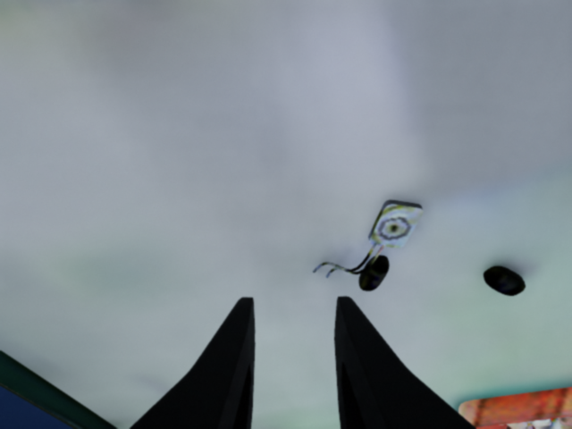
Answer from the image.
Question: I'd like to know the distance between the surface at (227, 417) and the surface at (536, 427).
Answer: 12.4 inches

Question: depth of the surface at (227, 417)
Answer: 2.9 inches

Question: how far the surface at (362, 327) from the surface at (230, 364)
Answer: 1.1 inches

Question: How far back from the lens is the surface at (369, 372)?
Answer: 3.1 inches

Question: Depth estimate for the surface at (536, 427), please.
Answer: 12.3 inches

